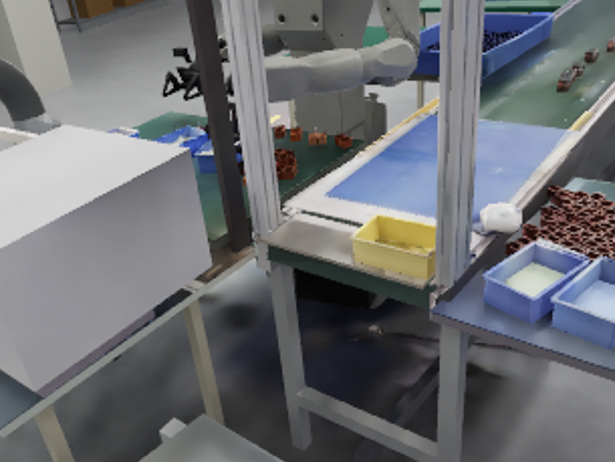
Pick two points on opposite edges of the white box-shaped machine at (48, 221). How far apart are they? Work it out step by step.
Physical span: about 45.5 cm
Endpoints: (16, 145), (104, 354)
Span in the image = sqrt((104 - 16)^2 + (354 - 145)^2) = 227 px
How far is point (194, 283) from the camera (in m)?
1.334
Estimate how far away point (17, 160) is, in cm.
120.0
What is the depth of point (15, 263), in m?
0.912
